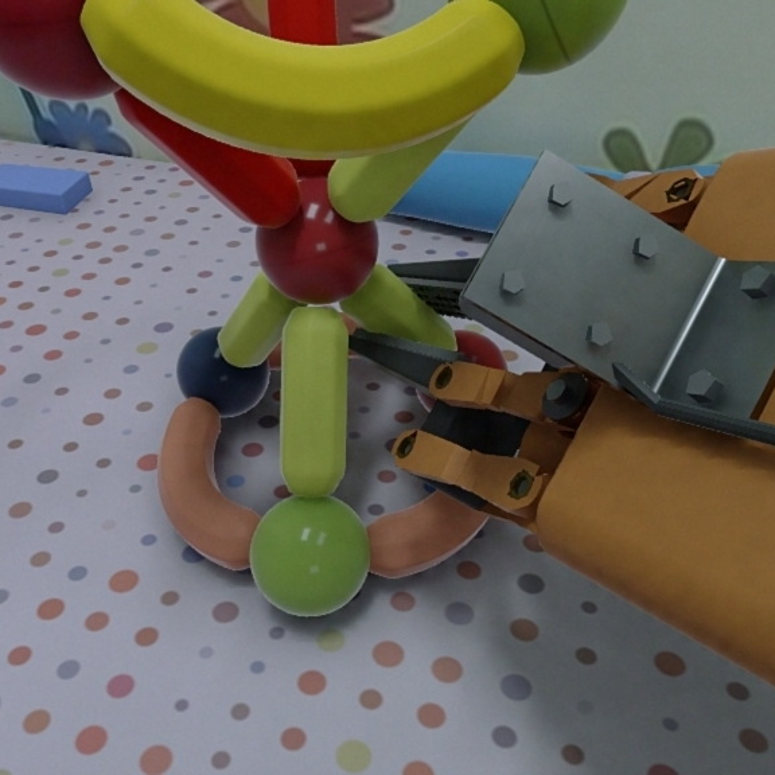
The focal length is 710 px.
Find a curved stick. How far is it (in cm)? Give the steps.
Location: (425, 524)
Endpoints: (411, 507), (437, 563)
Apparent span = sqrt((437 - 411)**2 + (563 - 507)**2) = 62 px
True span ~ 1.8 cm
Depth = focal length * true span / apparent span = 710 * 1.8 / 62 = 20.6 cm
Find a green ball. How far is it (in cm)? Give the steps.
Location: (331, 565)
Endpoints: (250, 555), (369, 555)
Apparent span = 369 - 250 = 119 px
True span ~ 3.3 cm
Depth = focal length * true span / apparent span = 710 * 3.3 / 119 = 19.7 cm
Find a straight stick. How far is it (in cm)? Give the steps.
Location: (320, 420)
Endpoints: (312, 497), (315, 306)
Apparent span = sqrt((315 - 312)**2 + (497 - 306)**2) = 191 px
True span ~ 5.3 cm
Depth = focal length * true span / apparent span = 710 * 5.3 / 191 = 19.7 cm
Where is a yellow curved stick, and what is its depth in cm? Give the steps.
Location: (279, 96)
Endpoints: (114, 80), (512, 80)
Apparent span = 512 - 114 = 398 px
True span ~ 6.8 cm
Depth = focal length * true span / apparent span = 710 * 6.8 / 398 = 12.1 cm
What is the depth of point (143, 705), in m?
0.194
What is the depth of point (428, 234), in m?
0.379
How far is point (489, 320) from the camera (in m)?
0.123
